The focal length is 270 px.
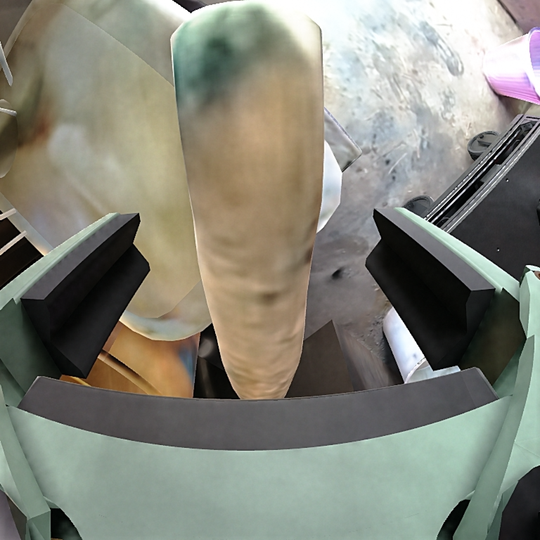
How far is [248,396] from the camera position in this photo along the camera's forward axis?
0.174 metres

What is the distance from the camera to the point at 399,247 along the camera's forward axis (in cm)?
7.0

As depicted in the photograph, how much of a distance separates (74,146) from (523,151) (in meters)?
0.838

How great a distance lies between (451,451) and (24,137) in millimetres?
193

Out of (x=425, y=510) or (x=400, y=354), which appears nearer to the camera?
(x=425, y=510)

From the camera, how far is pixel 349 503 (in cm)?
1.3

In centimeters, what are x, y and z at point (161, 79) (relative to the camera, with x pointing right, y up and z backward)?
(-4.8, 8.4, -9.2)

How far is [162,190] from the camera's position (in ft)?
0.383

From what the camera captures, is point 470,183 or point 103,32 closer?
point 103,32

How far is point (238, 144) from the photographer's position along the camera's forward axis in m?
0.073

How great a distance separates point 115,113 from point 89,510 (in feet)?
0.452

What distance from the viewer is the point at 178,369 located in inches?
10.49

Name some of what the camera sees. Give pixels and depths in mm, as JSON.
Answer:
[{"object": "wooden stick", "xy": [254, 241], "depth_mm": 94}]

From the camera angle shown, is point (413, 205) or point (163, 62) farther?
point (413, 205)

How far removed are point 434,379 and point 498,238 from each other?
0.779 metres

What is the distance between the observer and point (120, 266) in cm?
7.3

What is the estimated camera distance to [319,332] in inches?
43.79

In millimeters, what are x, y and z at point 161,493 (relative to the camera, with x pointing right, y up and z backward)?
(-8, -16, -14)
